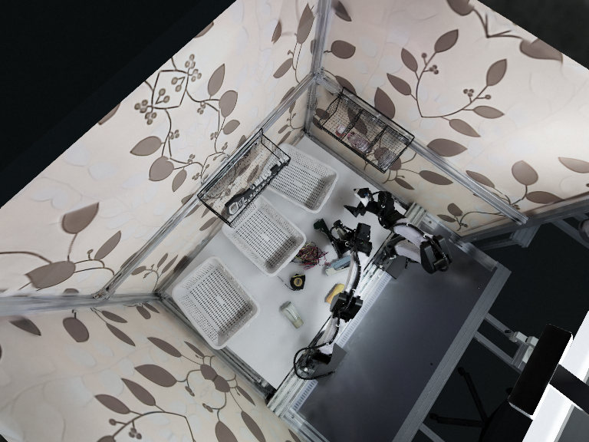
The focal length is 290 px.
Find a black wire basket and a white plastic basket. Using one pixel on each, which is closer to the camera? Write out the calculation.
Black wire basket: at (287, 162), depth ≈ 113.4 cm
White plastic basket: at (331, 181), depth ≈ 147.5 cm
Comparison: 113.4 < 147.5
Closer: black wire basket
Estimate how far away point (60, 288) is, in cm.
79.3
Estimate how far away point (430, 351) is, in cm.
136.1
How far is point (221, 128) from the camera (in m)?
0.933
